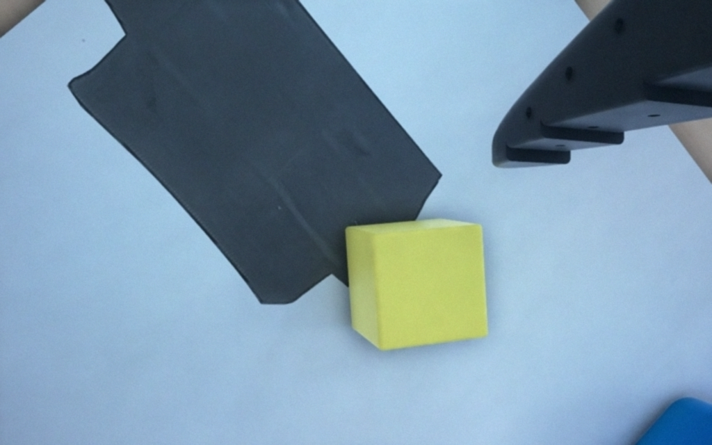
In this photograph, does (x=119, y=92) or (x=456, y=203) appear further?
(x=456, y=203)

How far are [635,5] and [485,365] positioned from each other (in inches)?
4.91

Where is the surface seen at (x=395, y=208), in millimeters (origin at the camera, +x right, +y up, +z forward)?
(10, 3, 182)

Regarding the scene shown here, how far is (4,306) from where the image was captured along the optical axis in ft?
0.529

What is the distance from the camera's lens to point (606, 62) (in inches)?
3.36

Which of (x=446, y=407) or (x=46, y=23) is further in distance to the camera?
(x=446, y=407)

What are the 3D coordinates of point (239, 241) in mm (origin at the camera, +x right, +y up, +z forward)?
(-27, -4, 173)

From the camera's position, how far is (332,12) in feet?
0.575

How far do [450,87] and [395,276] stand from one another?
5.4 centimetres

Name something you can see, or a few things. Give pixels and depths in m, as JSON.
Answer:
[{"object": "yellow cube", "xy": [434, 288], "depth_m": 0.159}]

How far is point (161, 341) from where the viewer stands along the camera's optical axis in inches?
6.69

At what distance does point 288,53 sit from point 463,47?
0.044m

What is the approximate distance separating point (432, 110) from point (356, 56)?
0.89 inches

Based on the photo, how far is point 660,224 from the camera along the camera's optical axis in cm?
20.1

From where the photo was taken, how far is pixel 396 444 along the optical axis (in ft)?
0.608

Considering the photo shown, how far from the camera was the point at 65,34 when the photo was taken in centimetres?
16.1

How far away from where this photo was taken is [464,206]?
0.611 ft
